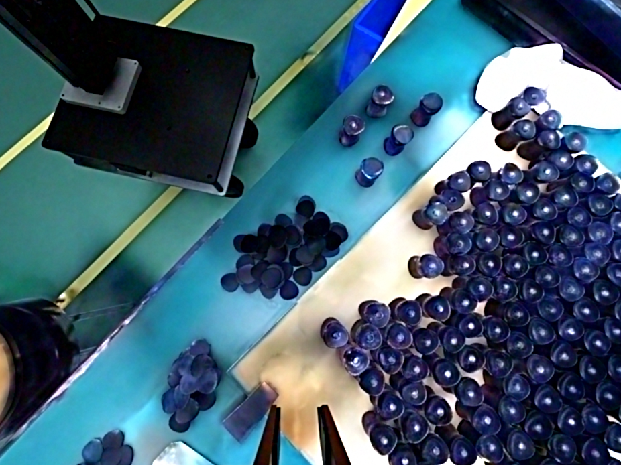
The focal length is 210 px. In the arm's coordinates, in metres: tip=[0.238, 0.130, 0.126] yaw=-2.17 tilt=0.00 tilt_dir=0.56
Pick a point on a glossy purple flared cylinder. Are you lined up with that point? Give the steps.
Glossy purple flared cylinder: pixel (334, 335)
Spot straight below the gripper: (298, 392)
Gap right in the image ≈ 0.032 m
Gap up in the image ≈ 0.057 m
Image right, in the arm's axes = (cos(yaw), sin(yaw)) = (cos(-2.17), sin(-2.17)) = (-0.564, -0.826)
Image up, in the arm's axes = (-sin(yaw), cos(yaw)) = (0.826, -0.564)
Move = gap right × image right + gap up × image up = 0.032 × (-0.564, -0.826) + 0.057 × (0.826, -0.564) = (0.029, -0.059) m
Target = tip + move = (0.238, 0.130) + (0.029, -0.059) = (0.267, 0.071) m
Length of the move = √(0.029² + (-0.059)²) = 0.066 m
Lined up (within 0.02 m)? 0.066 ≥ 0.02, so no
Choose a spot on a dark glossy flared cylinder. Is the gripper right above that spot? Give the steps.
Dark glossy flared cylinder: pixel (483, 210)
Spot straight below the gripper: (298, 392)
Gap right in the image ≈ 0.178 m
Gap up in the image ≈ 0.172 m
Image right, in the arm's axes = (cos(yaw), sin(yaw)) = (cos(-2.17), sin(-2.17)) = (-0.564, -0.826)
Image up, in the arm's axes = (-sin(yaw), cos(yaw)) = (0.826, -0.564)
Move = gap right × image right + gap up × image up = 0.178 × (-0.564, -0.826) + 0.172 × (0.826, -0.564) = (0.042, -0.244) m
Target = tip + move = (0.238, 0.130) + (0.042, -0.244) = (0.280, -0.114) m
Length of the move = √(0.042² + (-0.244)²) = 0.248 m
Lined up (within 0.02 m)? 0.248 ≥ 0.02, so no
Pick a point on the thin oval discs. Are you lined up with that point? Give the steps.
Thin oval discs: pixel (191, 384)
Spot straight below the gripper: (298, 392)
Gap right in the image ≈ -0.096 m
Gap up in the image ≈ 0.012 m
Image right, in the arm's axes = (cos(yaw), sin(yaw)) = (cos(-2.17), sin(-2.17)) = (-0.564, -0.826)
Image up, in the arm's axes = (-sin(yaw), cos(yaw)) = (0.826, -0.564)
Move = gap right × image right + gap up × image up = -0.096 × (-0.564, -0.826) + 0.012 × (0.826, -0.564) = (0.064, 0.073) m
Target = tip + move = (0.238, 0.130) + (0.064, 0.073) = (0.302, 0.203) m
Length of the move = √(0.064² + 0.073²) = 0.097 m
Lined up (within 0.02 m)? 0.097 ≥ 0.02, so no
